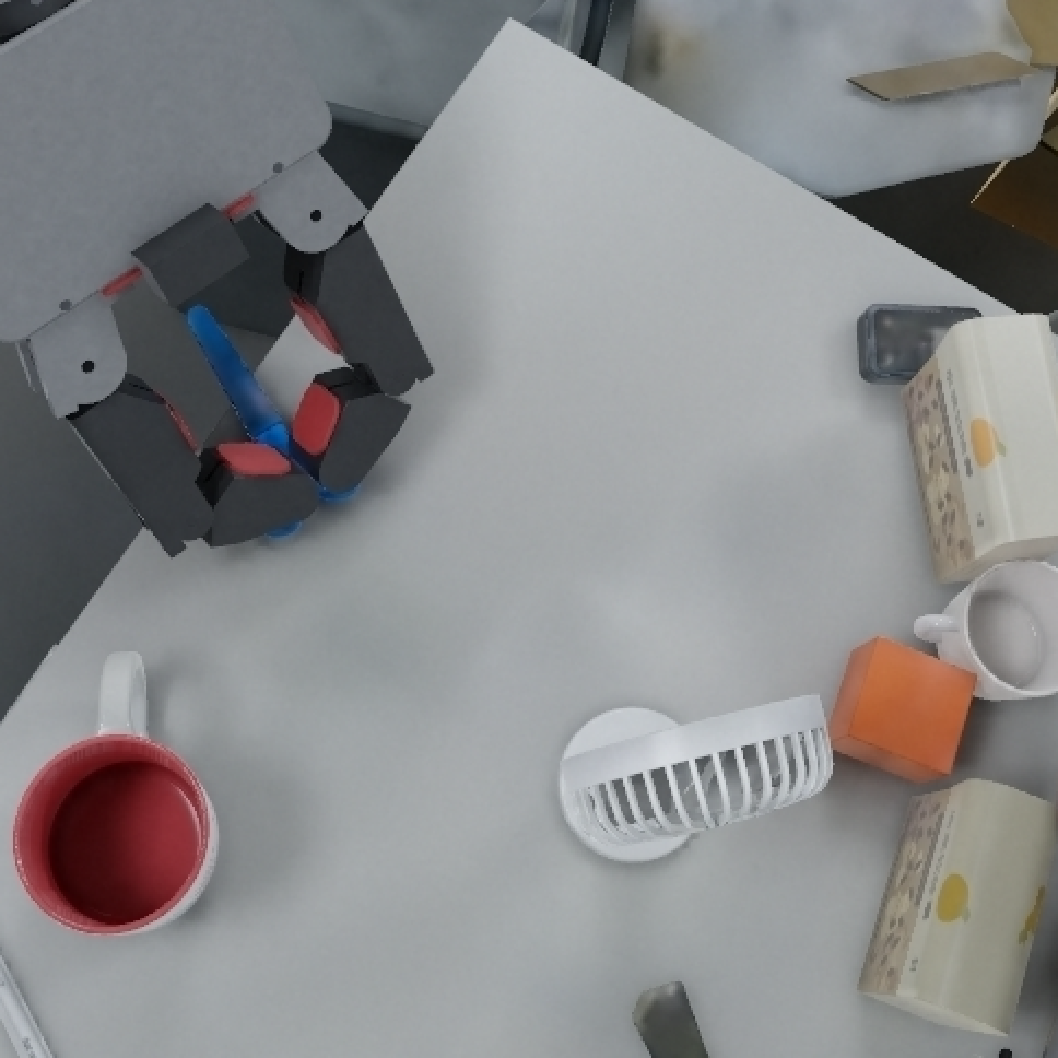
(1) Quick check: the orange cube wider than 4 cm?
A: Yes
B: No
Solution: A
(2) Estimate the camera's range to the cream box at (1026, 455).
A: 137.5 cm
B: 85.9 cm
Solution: B
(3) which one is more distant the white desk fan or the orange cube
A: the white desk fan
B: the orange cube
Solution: B
